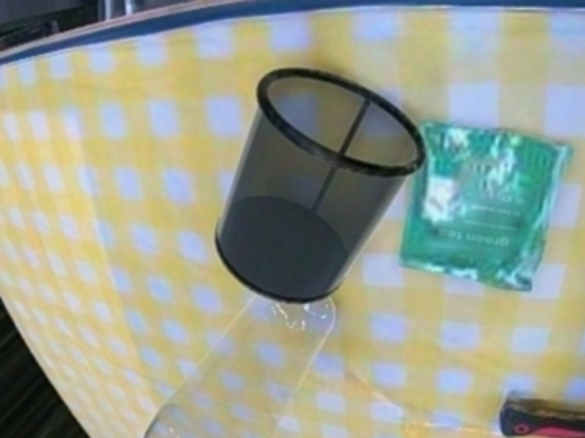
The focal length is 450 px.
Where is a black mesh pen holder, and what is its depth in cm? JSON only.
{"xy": [283, 197], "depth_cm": 19.8}
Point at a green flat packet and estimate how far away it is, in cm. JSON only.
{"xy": [496, 225], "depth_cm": 25.6}
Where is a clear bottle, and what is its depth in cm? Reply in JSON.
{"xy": [219, 429], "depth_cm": 19.3}
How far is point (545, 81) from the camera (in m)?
0.22
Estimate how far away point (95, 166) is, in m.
0.35
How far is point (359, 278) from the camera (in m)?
0.31
